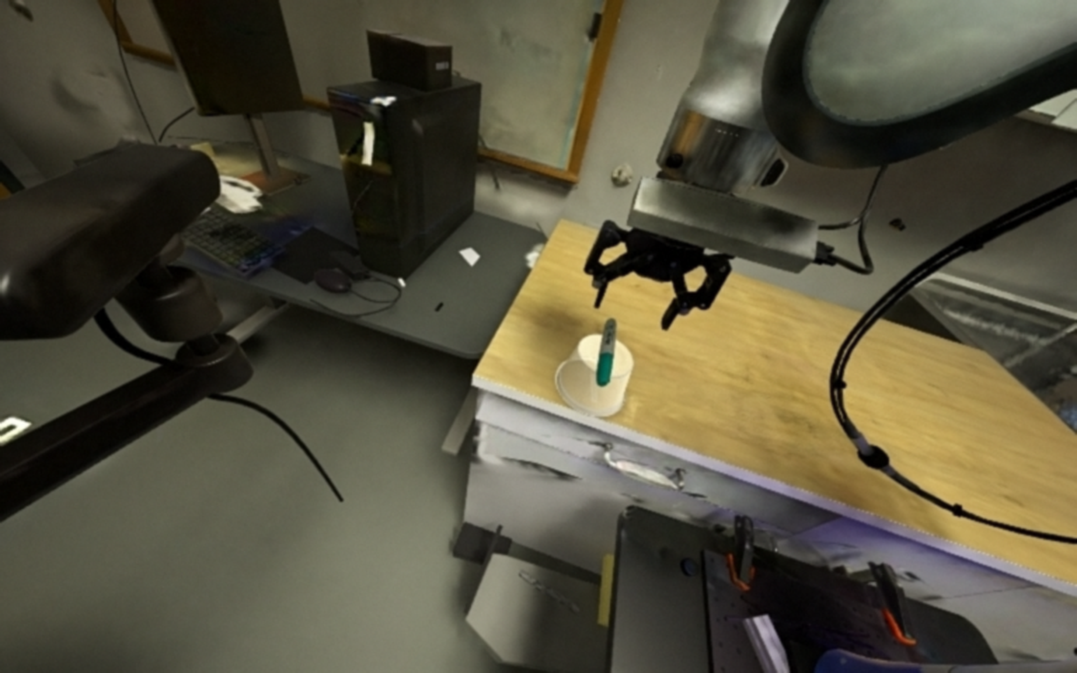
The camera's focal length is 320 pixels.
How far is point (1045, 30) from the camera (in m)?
0.107
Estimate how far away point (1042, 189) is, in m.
0.933
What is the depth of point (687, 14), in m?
0.869
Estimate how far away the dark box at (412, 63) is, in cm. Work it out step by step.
Real size ≈ 15.2 cm
Edge pixels: (388, 62), (451, 65)
Size in pixels = √((451 - 388)² + (65 - 62)²) = 63 px
Distance from the camera = focal length × real size / size in pixels = 320 × 15.2 / 63 = 77.2 cm
